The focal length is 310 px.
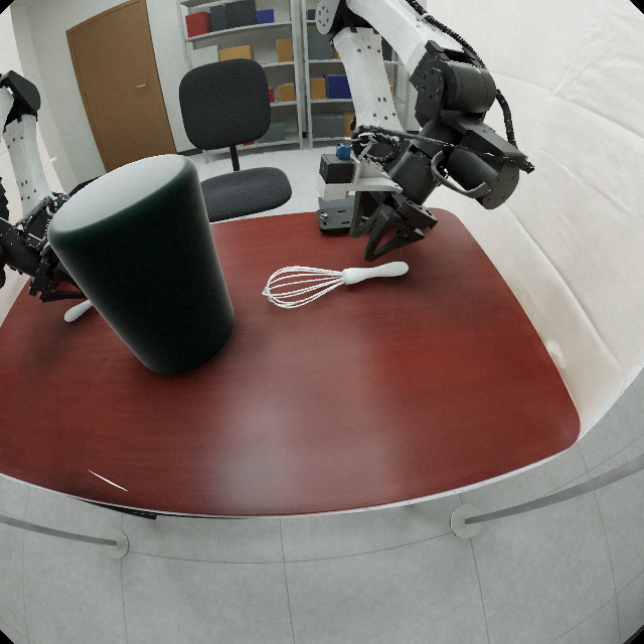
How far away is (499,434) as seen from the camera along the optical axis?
27.9 centimetres

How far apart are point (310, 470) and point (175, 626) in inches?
39.41

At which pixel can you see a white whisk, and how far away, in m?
[348,275], 0.402 m

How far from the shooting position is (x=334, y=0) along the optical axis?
25.6 cm

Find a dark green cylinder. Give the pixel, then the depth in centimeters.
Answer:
(135, 213), 19.0 centimeters

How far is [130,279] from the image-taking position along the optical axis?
0.723 ft

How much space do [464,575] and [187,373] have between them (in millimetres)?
1015

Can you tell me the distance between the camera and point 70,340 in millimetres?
379

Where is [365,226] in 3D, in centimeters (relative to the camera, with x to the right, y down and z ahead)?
(6.1, -13.3, 41.1)

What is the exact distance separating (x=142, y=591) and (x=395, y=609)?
2.729 feet

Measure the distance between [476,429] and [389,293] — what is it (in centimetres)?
21.4

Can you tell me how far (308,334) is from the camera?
37.5cm

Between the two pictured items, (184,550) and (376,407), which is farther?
(184,550)

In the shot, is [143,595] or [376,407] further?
[143,595]

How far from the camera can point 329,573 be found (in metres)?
0.716

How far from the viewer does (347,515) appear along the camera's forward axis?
0.837 m

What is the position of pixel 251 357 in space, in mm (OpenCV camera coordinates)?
(-84, 42, 356)

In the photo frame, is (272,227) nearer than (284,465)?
No

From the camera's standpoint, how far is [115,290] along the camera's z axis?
0.728ft
